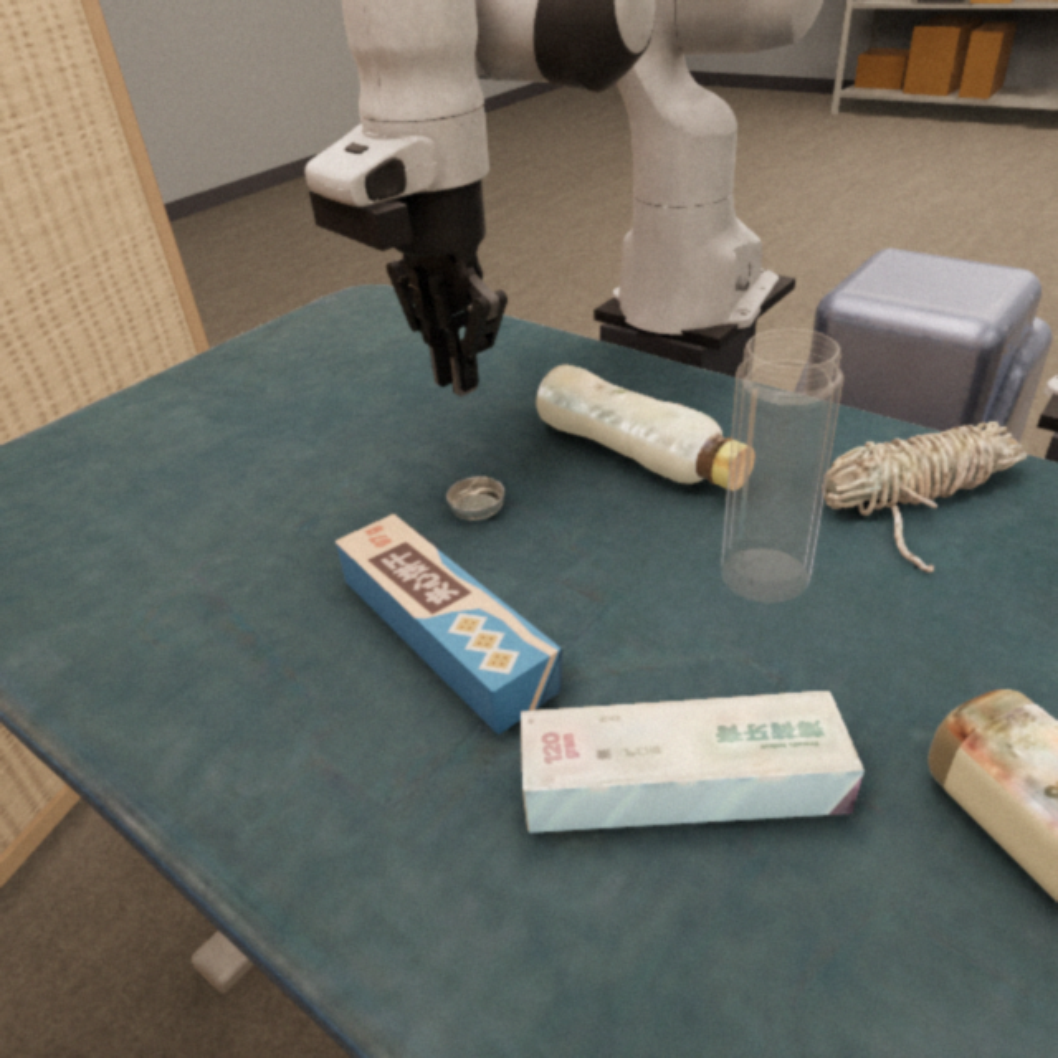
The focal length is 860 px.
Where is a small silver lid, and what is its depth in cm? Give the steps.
Location: (462, 493)
Opposite edges: (446, 498), (502, 498)
Apparent span = 502 - 446 = 56 px
Real span ≈ 5.0 cm
Depth = focal length * real span / apparent span = 860 * 5.0 / 56 = 76.8 cm
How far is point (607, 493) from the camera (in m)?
0.77
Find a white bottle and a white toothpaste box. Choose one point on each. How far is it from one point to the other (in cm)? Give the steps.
White bottle: pixel (658, 445), depth ≈ 74.2 cm
White toothpaste box: pixel (615, 761), depth ≈ 48.8 cm
Gap across the image ≈ 21.3 cm
Depth gap = 74.2 - 48.8 = 25.4 cm
Straight-line distance = sqrt(gap across the image^2 + depth gap^2) = sqrt(21.3^2 + 25.4^2) = 33.1 cm
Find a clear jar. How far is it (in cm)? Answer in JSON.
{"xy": [771, 376], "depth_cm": 53.8}
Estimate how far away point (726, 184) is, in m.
0.93
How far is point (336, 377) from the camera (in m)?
0.99
